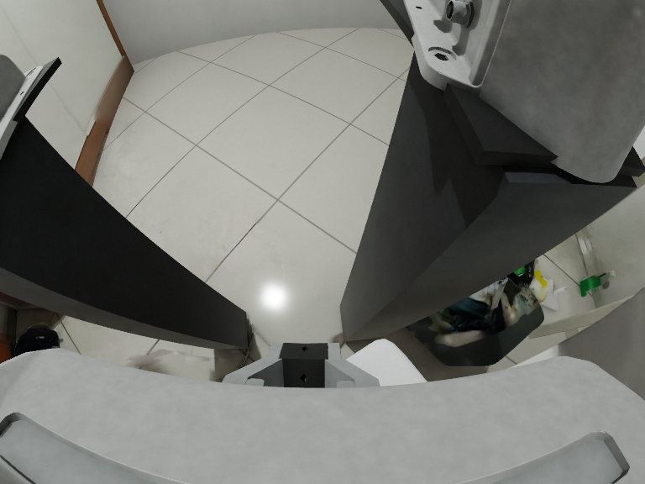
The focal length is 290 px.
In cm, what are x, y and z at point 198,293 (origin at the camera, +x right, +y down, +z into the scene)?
(-28.7, 12.0, 62.6)

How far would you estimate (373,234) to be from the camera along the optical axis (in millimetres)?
412

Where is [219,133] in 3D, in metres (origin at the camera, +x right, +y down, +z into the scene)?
(-0.546, -0.577, 1.407)

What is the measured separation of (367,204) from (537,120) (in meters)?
1.17

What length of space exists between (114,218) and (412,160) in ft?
1.24

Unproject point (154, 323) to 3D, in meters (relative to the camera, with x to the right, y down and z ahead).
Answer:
(-0.277, 0.134, 0.411)

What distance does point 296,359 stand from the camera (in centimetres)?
10.4

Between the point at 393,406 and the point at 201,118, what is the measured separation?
1723mm

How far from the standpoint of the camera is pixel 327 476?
4.1 centimetres

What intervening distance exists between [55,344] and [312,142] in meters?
1.63

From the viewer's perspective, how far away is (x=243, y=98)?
1.51 meters

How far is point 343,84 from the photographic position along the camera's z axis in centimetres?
157.6

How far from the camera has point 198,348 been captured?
3.321ft

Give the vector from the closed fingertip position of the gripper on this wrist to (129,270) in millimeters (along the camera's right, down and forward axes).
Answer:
(-275, -8, 238)

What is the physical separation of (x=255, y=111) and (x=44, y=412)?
1650 mm

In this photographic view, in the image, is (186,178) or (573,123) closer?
(573,123)

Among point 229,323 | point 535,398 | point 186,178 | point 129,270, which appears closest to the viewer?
point 535,398

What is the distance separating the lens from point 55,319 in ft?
3.25

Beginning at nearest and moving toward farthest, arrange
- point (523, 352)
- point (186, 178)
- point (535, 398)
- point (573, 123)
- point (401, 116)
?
1. point (535, 398)
2. point (573, 123)
3. point (401, 116)
4. point (523, 352)
5. point (186, 178)

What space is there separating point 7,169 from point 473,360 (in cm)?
103.7

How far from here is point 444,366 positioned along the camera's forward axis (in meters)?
1.01

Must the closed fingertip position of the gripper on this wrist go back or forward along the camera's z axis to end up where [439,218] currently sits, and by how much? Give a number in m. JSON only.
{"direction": "forward", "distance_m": 0.067}

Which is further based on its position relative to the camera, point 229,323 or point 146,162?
point 146,162

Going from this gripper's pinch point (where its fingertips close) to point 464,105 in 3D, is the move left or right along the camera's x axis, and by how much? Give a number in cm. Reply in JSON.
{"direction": "right", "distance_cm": 7.4}

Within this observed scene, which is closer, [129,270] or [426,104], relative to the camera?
[426,104]

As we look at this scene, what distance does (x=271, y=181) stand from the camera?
1.30 m

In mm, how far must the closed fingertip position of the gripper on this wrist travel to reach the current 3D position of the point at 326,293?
1002
